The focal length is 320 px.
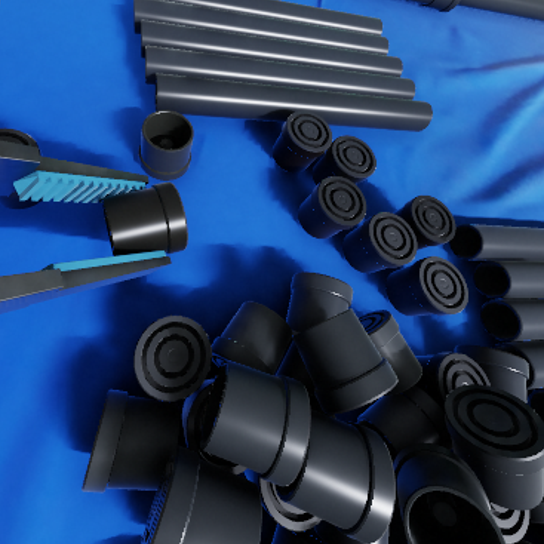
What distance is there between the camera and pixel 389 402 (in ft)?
0.606

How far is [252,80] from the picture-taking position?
203 millimetres

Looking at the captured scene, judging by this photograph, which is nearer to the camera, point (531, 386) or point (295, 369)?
point (295, 369)

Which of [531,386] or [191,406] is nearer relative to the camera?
[191,406]

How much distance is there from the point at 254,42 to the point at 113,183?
6.70 inches

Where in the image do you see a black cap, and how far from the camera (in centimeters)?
(503, 435), 15.5 centimeters

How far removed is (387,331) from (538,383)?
4.12 inches

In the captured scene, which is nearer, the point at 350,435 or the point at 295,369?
the point at 350,435

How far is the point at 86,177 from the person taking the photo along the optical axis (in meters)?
0.106

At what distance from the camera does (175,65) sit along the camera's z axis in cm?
17.8

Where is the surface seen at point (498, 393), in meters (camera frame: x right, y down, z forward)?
(0.094, 0.047, 0.168)

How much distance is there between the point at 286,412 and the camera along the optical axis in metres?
0.120

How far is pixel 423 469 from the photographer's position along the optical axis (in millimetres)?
149

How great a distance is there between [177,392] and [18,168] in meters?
0.102

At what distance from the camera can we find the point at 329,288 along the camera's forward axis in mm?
172

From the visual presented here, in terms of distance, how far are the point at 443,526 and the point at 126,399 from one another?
131mm

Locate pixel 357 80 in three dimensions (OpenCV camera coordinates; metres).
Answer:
(0.065, -0.153, 0.234)

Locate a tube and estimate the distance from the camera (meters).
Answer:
(236, 105), 0.193 meters

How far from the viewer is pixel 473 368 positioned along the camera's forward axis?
0.644ft
